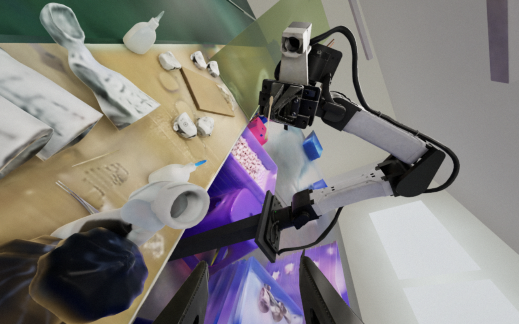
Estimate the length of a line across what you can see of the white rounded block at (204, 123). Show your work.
Actual span ≈ 5.5 cm
Edge pixels: (204, 116), (204, 136)
Span in pixels = 136 - 116 = 20 px
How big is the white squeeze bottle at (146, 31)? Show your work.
Actual span ≈ 8.5 cm
Edge pixels: (129, 49), (158, 20)
Span in pixels = sqrt((158 - 129)^2 + (49 - 20)^2) = 41 px
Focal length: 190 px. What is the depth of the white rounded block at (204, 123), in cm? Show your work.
Distance from the camera = focal length * actual span / span in pixels = 190 * 5.5 / 20 = 52.2 cm
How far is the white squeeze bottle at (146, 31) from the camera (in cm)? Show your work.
Distance from the camera = focal length * actual span / span in pixels = 190 * 8.5 / 41 = 39.4 cm
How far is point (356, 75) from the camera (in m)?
0.315
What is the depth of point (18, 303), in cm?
12.6
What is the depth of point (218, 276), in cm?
113.0
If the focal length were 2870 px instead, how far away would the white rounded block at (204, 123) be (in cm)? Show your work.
Distance from the camera = focal length * actual span / span in pixels = 2870 * 5.5 / 20 = 789.2 cm
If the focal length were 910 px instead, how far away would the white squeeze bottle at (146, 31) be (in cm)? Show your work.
Distance from the camera = focal length * actual span / span in pixels = 910 * 8.5 / 41 = 188.7 cm
